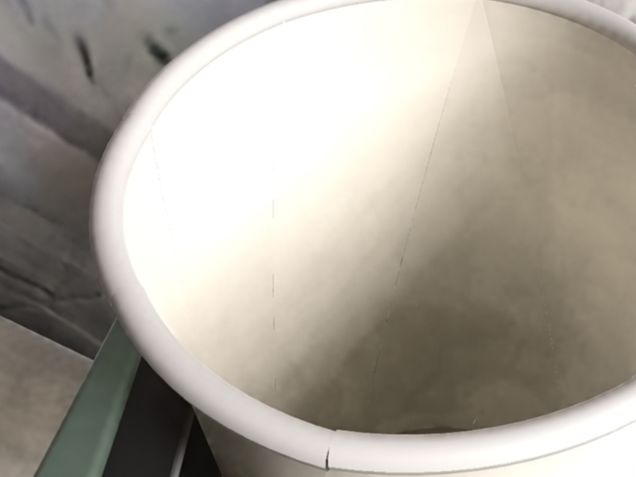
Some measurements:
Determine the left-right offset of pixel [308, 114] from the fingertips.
Approximately 0.016 metres to the left.
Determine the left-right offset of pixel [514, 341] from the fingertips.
Approximately 0.013 metres to the right.
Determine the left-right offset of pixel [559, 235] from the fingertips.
Approximately 0.018 metres to the right.
